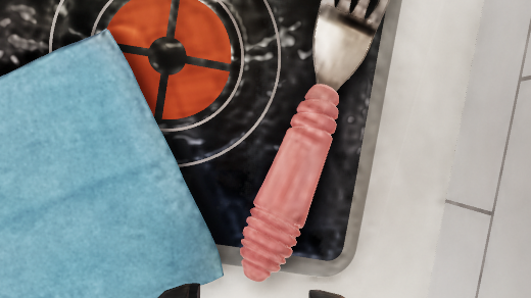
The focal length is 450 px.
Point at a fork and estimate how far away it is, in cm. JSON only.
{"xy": [283, 183], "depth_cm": 17.2}
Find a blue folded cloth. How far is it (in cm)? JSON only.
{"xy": [16, 267], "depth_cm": 17.7}
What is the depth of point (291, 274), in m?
0.198
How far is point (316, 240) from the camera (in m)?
0.193
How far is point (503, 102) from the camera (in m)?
0.169
